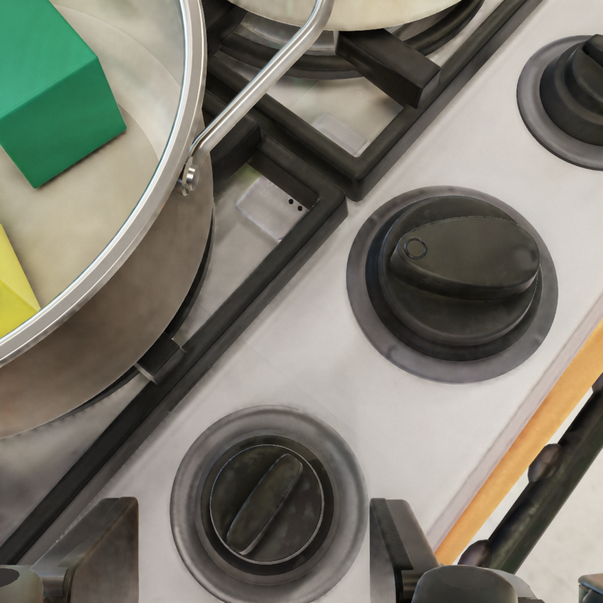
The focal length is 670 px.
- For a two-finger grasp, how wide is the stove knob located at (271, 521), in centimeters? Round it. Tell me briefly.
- About 4 centimeters, judging by the image.
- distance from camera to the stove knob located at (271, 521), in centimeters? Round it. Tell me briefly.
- Maybe 15 centimeters.
